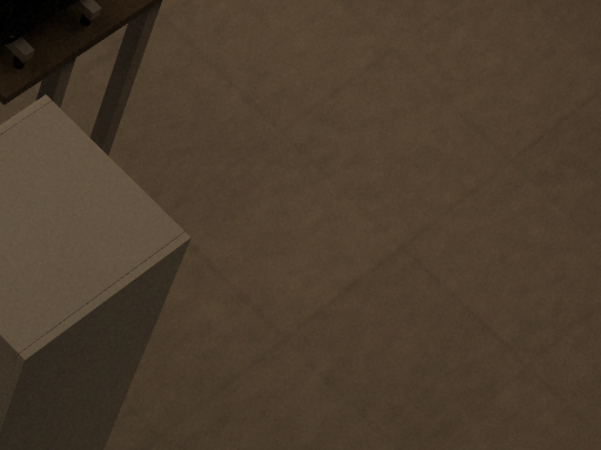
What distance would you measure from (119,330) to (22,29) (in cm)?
56.9

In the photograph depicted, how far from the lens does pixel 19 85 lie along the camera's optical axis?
391.1 centimetres

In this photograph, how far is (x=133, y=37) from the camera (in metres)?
4.164

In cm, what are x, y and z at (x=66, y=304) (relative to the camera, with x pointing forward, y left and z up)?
(340.2, 30.5, -10.4)

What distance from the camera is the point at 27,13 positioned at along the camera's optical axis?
12.847 ft

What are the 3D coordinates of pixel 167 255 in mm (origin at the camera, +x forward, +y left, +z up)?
(3485, 177, -41)

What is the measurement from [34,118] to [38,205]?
14.1cm

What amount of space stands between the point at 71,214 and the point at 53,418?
0.337m

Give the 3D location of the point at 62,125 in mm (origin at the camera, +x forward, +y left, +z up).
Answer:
(3554, 323, 136)

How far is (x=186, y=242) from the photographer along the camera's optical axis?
3.508 metres

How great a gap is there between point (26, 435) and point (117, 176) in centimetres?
38.7

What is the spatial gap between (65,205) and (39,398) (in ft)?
0.877

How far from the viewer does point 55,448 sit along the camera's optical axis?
3.782m

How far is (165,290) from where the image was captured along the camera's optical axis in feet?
11.826

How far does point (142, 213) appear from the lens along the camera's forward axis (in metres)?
3.510

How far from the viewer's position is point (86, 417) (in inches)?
149.05

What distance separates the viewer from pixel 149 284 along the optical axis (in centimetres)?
352.4

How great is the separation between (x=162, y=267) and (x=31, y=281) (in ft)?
0.643
